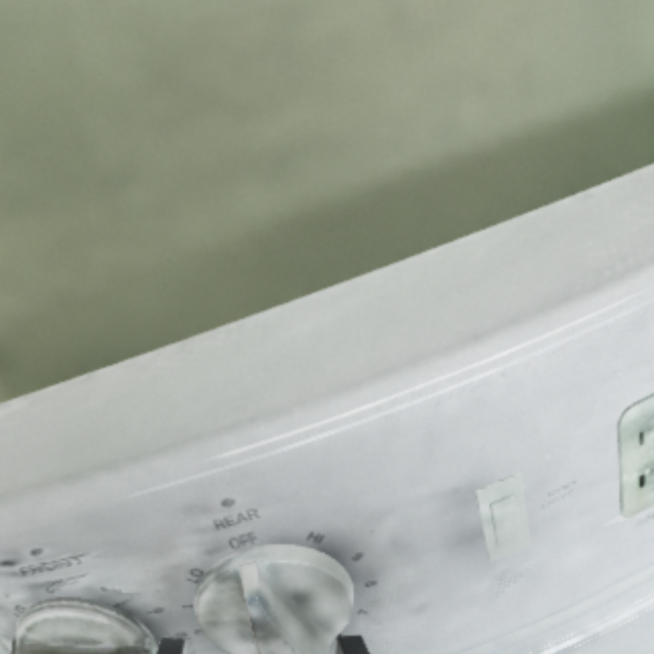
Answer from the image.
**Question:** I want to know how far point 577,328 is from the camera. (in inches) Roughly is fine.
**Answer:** 7 inches

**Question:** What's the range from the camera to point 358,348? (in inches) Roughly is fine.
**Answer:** 7 inches

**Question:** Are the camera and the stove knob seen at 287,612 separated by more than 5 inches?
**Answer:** Yes

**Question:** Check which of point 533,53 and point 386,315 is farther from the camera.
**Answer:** Point 533,53

